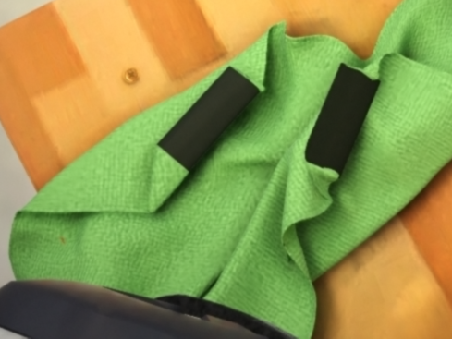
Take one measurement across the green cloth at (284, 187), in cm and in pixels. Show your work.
True size: about 10.3 cm
Edge pixels: (210, 74), (335, 264)
Size in pixels = sqrt((335 - 210)^2 + (264 - 74)^2) = 227 px
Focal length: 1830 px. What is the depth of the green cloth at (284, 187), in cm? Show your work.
Depth = focal length * true size / size in pixels = 1830 * 10.3 / 227 = 83.0 cm
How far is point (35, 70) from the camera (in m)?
0.848
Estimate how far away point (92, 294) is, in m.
0.444
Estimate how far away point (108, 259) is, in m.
0.801
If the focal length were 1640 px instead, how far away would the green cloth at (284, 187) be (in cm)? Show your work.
Depth = focal length * true size / size in pixels = 1640 * 10.3 / 227 = 74.4 cm
